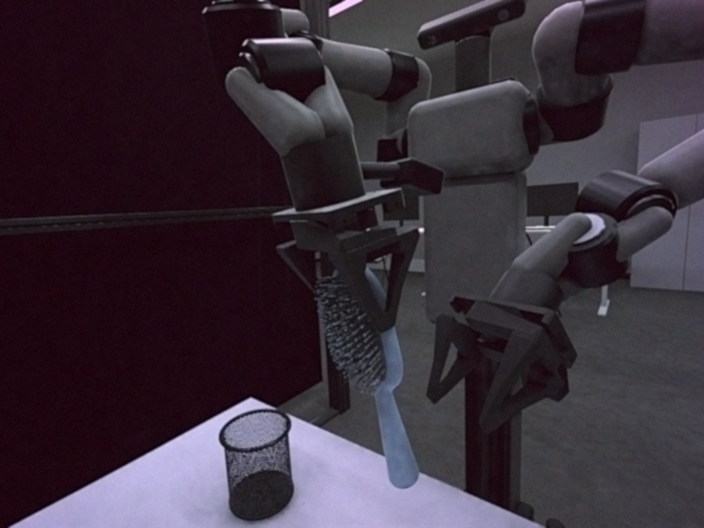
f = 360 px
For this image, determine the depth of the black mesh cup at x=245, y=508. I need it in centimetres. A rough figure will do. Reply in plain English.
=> The range from the camera to the black mesh cup at x=245, y=508 is 46 cm.
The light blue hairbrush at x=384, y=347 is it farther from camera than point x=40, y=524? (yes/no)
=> No
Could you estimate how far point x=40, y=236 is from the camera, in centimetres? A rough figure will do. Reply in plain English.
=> The distance between the lens and point x=40, y=236 is 105 cm.
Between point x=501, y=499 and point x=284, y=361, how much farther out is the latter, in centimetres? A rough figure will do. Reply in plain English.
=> Relative to point x=501, y=499, point x=284, y=361 is further back by 100 cm.
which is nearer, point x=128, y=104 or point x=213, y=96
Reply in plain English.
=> In the depth comparison of point x=128, y=104 and point x=213, y=96, the closer one is point x=128, y=104.
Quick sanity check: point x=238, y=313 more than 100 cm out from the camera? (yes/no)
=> Yes
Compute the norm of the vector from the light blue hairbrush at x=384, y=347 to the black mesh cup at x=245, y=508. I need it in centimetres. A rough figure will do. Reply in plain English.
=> The light blue hairbrush at x=384, y=347 and the black mesh cup at x=245, y=508 sit about 34 cm from each other.
